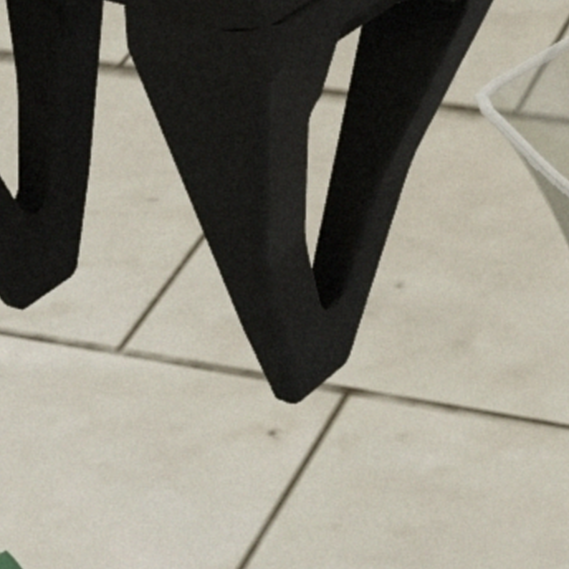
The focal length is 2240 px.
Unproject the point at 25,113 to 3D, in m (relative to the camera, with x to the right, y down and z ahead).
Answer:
(-0.040, -0.027, 0.350)

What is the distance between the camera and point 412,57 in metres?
0.31

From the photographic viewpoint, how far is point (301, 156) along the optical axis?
28.3 centimetres

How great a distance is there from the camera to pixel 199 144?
10.94 inches

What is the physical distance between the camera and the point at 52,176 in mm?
349

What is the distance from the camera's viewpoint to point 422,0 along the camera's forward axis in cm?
30.6

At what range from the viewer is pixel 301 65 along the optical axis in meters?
0.27

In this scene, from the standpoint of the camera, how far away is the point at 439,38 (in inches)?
12.03

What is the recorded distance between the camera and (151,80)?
27.2cm

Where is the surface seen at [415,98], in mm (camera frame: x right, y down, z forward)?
(18, -26, 309)

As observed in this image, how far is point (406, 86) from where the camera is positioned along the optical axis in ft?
1.01
